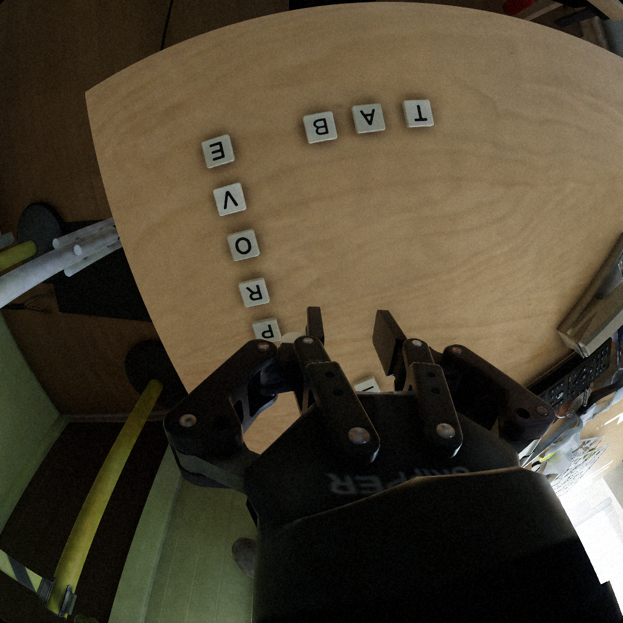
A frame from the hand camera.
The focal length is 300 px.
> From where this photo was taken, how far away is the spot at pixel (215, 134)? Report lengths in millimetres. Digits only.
165
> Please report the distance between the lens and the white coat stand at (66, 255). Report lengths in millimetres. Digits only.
373
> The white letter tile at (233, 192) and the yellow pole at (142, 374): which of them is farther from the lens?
yellow pole
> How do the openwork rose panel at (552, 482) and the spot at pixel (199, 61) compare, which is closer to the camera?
spot at pixel (199, 61)
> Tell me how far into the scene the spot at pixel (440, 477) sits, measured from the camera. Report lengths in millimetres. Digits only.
41
